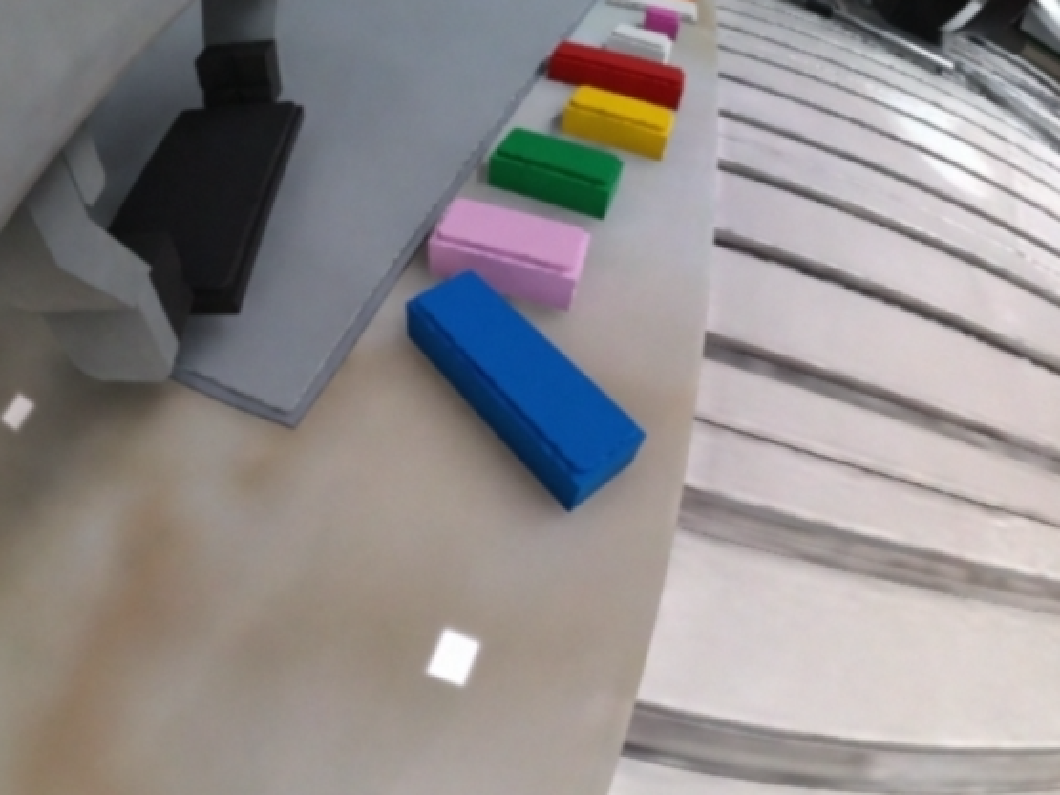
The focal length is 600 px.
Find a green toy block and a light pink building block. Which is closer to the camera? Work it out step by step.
Green toy block: at (572, 178), depth ~ 14.2 cm
Light pink building block: at (530, 257), depth ~ 12.0 cm
Compare the depths: 12.0 < 14.2
Answer: light pink building block
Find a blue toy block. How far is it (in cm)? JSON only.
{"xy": [564, 415], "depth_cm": 9.5}
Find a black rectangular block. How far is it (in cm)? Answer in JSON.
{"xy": [209, 188], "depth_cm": 10.6}
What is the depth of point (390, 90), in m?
0.184
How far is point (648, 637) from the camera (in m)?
0.081
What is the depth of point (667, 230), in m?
0.145
